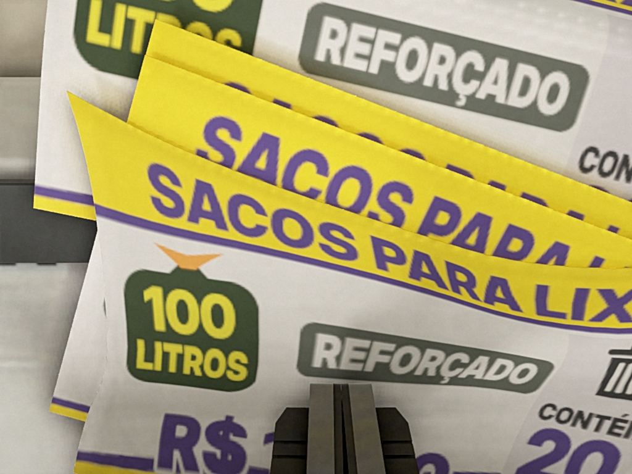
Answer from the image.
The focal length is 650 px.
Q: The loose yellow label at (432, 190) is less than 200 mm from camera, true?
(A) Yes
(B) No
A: A
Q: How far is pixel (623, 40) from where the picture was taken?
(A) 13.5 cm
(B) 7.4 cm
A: A
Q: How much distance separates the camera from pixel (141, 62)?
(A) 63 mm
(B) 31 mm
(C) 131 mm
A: C
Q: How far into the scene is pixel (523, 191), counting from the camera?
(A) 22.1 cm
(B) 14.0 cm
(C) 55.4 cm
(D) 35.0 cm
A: B
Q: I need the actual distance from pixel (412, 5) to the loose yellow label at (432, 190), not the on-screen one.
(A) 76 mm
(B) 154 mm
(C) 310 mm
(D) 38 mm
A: D
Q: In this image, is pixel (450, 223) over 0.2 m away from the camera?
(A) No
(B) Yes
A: A
